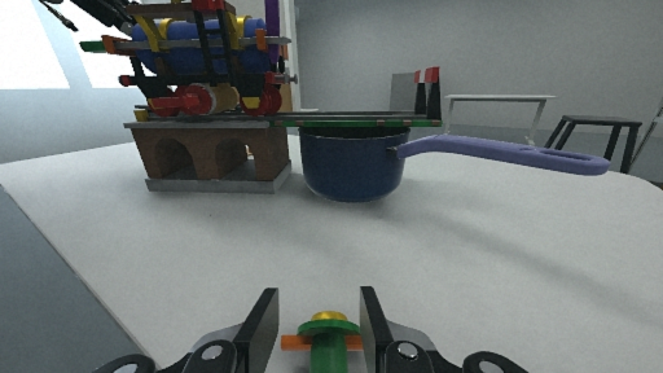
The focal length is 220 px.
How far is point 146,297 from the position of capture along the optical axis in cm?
17.9

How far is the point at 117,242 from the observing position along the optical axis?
0.799 ft

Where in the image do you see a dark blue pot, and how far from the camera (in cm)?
(345, 159), 27.9 cm

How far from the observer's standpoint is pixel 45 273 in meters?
1.207

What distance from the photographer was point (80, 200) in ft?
1.117

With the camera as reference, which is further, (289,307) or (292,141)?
(292,141)

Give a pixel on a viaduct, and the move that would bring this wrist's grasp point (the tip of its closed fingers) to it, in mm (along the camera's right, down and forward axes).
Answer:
[205, 149], offset (-181, -112, 223)

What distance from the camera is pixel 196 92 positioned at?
0.296m

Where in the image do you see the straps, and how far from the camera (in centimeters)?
[175, 12], 24.6 centimeters

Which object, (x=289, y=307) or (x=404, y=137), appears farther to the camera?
(x=404, y=137)

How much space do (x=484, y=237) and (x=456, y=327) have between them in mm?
127

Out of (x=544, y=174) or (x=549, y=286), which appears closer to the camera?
(x=549, y=286)

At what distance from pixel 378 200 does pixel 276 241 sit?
6.28 inches

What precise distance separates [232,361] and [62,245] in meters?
0.323

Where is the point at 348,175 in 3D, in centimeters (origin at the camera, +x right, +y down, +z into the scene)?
(2.3, -1.4, 28.7)

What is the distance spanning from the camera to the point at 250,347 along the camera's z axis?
0.223ft

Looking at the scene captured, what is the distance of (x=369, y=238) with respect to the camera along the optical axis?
243mm

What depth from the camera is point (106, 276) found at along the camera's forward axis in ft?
0.654

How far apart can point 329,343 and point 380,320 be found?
2.37 inches

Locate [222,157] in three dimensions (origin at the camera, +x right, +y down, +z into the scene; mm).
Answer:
(-173, -46, 351)
